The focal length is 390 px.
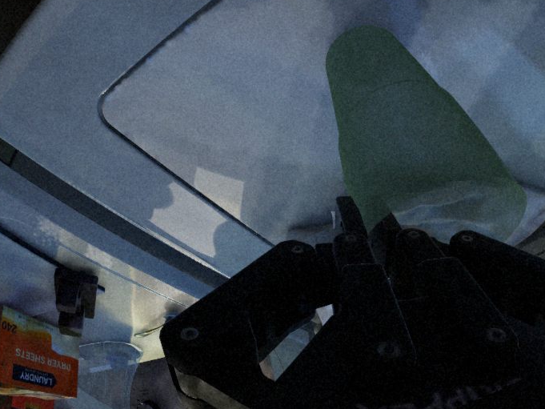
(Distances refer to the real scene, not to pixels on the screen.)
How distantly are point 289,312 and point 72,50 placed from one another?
225mm

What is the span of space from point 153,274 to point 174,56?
12.00 inches

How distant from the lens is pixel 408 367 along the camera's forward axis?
0.228 ft

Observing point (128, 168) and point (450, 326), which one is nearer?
point (450, 326)

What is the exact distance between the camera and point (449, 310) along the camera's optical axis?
8.6 cm

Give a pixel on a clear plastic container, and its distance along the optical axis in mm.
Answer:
(107, 385), 620 mm

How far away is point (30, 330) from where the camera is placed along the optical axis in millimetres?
555

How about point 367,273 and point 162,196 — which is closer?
point 367,273

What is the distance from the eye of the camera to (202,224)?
0.391m

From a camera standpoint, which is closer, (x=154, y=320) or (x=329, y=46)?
(x=329, y=46)

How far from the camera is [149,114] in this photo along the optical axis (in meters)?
0.277

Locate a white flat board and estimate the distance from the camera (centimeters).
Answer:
(17, 267), 43.3 centimeters

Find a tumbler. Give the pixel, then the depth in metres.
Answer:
(417, 121), 0.148 metres

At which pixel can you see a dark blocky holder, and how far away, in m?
(74, 288), 0.436 m

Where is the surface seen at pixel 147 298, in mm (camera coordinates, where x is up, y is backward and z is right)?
(-136, -525, -178)

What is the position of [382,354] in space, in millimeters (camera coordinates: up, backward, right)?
(-31, -72, 22)

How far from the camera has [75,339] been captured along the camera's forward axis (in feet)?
2.094

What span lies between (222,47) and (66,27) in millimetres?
108

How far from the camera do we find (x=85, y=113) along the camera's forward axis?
10.68 inches

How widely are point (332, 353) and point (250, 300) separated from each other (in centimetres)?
2.7

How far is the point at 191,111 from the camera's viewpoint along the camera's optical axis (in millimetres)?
277
